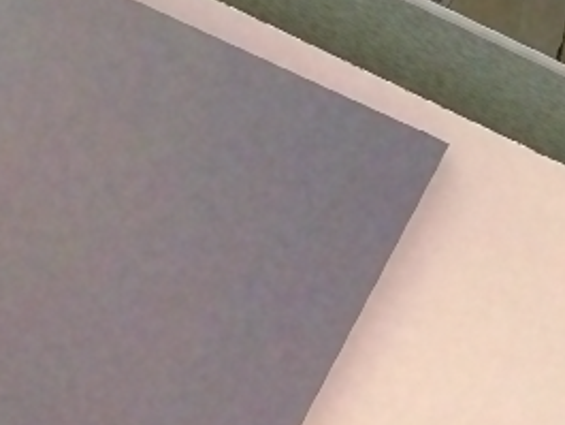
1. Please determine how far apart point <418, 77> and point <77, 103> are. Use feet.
0.5 ft.
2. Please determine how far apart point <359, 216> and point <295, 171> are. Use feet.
0.1 ft.
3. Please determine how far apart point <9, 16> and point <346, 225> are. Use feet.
0.5 ft.
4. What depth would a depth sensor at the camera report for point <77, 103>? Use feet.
6.7 ft.
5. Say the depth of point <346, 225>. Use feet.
6.7 ft.
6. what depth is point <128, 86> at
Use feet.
6.8 ft.
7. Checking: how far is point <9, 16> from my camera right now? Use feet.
6.8 ft.
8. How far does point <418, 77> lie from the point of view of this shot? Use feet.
7.0 ft.
